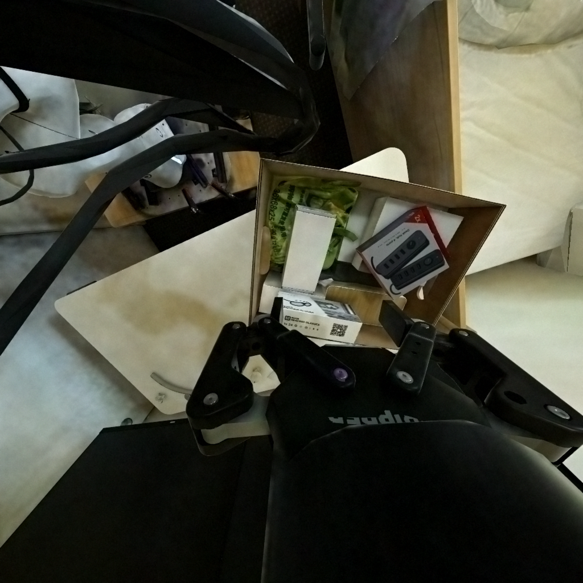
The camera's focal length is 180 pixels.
Comparing the flat white box at [390, 208] and pixel [375, 306], the more distant object is pixel [375, 306].
Along the camera's viewing axis, pixel [510, 238] is 0.809 m out.
The difference in camera distance, pixel [330, 95] minus pixel [386, 16], is 0.656 m.
The small box at [305, 254] has a depth from the camera of 0.363 m.
For pixel [343, 131] versus pixel [569, 48], closer to the camera is pixel [569, 48].
